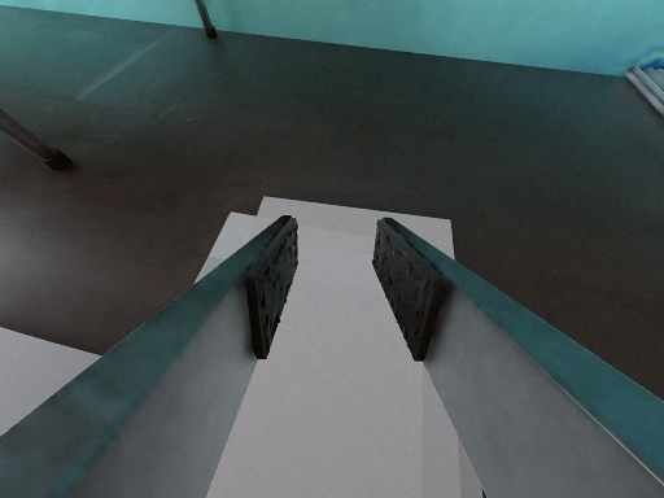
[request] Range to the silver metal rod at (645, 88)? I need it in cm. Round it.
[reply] roughly 25 cm
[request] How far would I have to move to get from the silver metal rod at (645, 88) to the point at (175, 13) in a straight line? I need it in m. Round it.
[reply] roughly 0.63 m
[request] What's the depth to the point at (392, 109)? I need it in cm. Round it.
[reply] roughly 23 cm
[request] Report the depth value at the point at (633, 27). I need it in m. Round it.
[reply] roughly 0.24 m
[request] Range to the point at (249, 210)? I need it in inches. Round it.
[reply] roughly 6 in
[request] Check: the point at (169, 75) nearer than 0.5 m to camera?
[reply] yes
